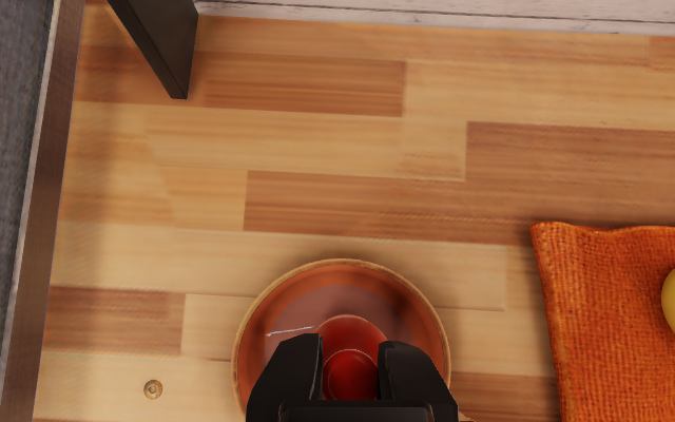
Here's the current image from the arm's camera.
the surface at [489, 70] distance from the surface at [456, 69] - 0.6 inches.
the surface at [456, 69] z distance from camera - 12.1 inches.
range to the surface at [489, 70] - 12.0 inches.
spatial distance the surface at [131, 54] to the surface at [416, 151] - 5.8 inches.
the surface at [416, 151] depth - 11.8 inches.
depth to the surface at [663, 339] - 10.8 inches.
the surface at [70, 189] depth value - 11.7 inches.
